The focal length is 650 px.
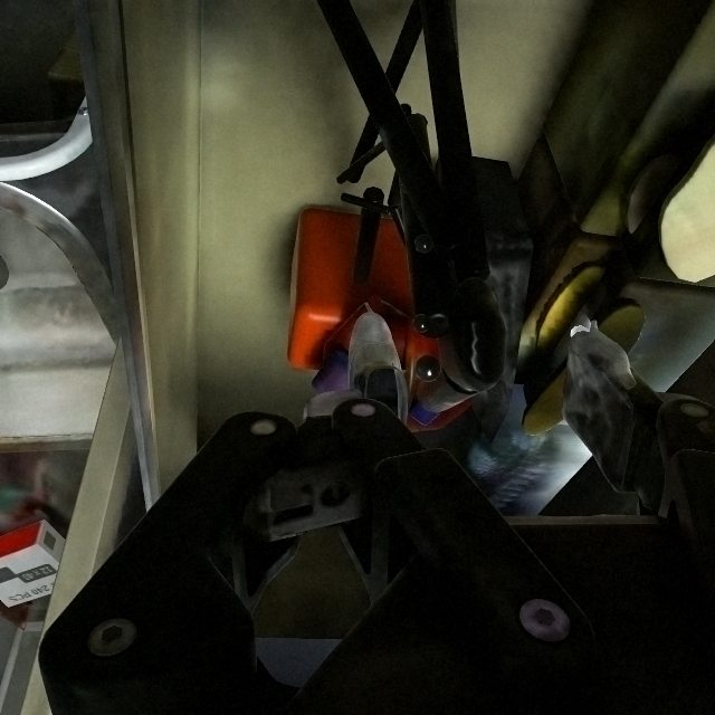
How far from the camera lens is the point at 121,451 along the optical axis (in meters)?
0.328

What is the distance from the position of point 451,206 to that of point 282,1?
20.3 cm

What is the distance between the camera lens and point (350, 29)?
207mm

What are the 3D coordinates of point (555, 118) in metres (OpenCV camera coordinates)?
(0.111, -0.134, 0.365)

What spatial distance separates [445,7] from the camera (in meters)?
0.207

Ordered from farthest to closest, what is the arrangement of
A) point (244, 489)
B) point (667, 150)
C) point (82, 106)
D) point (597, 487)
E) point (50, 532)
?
point (50, 532) > point (82, 106) > point (597, 487) > point (667, 150) > point (244, 489)

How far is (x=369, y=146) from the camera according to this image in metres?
0.280

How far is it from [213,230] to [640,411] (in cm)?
35.9

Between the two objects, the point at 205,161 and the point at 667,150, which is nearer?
the point at 667,150

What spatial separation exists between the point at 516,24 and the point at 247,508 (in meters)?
0.317

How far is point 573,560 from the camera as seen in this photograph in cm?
8.8

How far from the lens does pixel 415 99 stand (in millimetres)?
371

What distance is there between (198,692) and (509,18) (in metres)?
0.353

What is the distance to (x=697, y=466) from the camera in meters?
0.098

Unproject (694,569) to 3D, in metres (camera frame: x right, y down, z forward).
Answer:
(0.043, 0.027, 0.083)

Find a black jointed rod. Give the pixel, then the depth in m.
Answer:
(470, 327), 0.167 m

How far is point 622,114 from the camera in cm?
29.6

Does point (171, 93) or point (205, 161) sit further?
point (205, 161)
